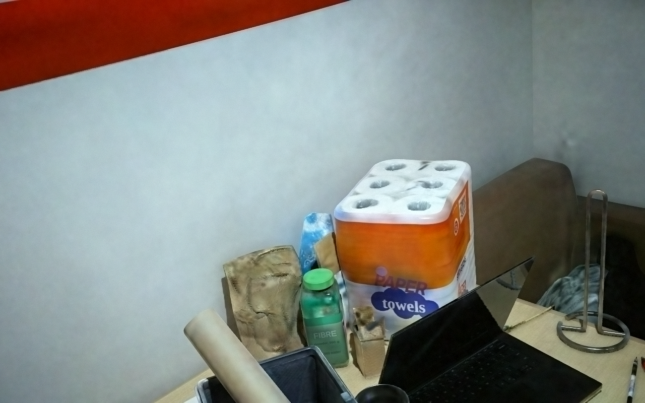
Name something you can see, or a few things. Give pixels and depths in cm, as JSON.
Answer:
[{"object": "cardboard tube", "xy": [239, 377], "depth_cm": 66.2}, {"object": "metal stand", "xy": [585, 304], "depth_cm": 123.0}, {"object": "small carton", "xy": [372, 354], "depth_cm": 120.3}, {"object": "green container", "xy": [328, 325], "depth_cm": 122.0}]

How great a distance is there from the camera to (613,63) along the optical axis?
71.19 inches

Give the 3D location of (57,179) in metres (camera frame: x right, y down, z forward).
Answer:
(-0.445, -0.037, 1.038)

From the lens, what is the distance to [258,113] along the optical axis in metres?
1.29

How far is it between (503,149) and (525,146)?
0.14 meters

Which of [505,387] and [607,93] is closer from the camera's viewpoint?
[505,387]

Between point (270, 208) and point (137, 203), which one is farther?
point (270, 208)

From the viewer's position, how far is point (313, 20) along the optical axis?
52.94 inches

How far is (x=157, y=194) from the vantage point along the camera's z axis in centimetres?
117.1

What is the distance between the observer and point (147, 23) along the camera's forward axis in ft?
3.58

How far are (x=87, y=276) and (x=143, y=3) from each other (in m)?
0.49

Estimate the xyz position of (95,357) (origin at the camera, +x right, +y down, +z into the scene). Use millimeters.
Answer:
(-421, 290, 1150)

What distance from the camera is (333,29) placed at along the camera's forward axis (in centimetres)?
138.9

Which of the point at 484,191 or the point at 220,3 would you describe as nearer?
the point at 220,3

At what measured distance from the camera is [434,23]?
162.2 cm

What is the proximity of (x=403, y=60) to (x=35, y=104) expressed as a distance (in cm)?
90.6

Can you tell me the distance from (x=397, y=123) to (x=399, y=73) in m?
0.13

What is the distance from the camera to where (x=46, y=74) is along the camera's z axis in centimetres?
99.2
